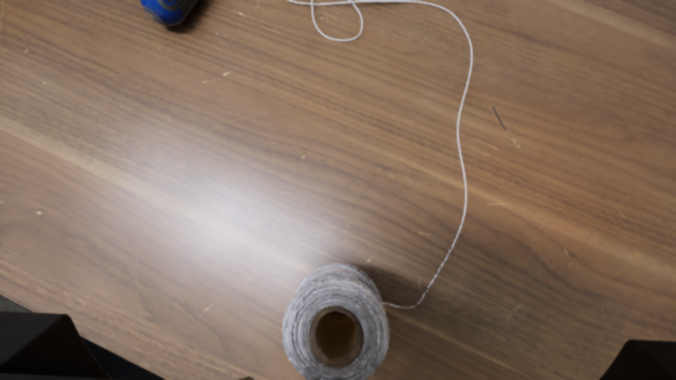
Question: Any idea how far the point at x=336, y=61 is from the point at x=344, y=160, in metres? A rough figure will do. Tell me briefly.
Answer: Best guess: 0.08 metres.

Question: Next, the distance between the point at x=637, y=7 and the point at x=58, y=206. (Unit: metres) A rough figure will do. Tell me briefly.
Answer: 0.49 metres

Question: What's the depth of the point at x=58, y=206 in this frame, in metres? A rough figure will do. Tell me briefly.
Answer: Its depth is about 0.27 metres.

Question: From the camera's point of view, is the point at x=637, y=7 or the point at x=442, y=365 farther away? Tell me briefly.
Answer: Farther: the point at x=637, y=7

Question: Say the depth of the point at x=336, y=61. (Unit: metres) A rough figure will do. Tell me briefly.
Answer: 0.28 metres.

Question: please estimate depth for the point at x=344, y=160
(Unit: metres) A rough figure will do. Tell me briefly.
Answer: Maybe 0.27 metres.

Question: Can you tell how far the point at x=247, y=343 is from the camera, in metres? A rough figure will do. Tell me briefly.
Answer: I'd say 0.25 metres.

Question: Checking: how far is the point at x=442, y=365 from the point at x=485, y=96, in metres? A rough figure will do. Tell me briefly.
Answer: Close to 0.21 metres.

